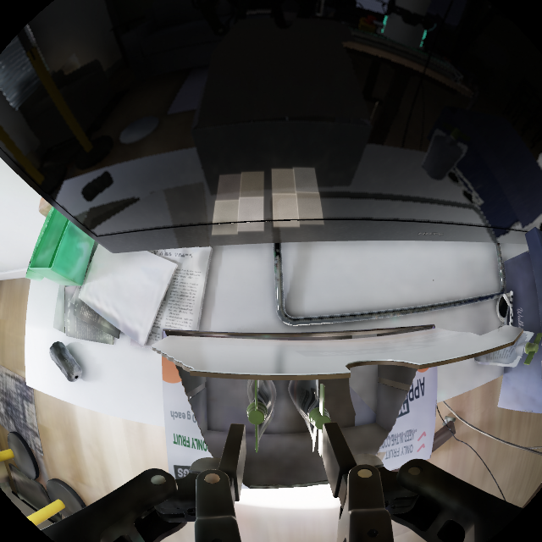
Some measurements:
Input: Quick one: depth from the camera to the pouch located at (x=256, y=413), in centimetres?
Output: 16 centimetres
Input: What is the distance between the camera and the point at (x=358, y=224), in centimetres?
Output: 27 centimetres
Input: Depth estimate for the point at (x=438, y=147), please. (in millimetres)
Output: 144 millimetres
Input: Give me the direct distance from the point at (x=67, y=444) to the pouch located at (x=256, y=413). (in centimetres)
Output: 145 centimetres
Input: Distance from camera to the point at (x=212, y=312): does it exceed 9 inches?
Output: yes
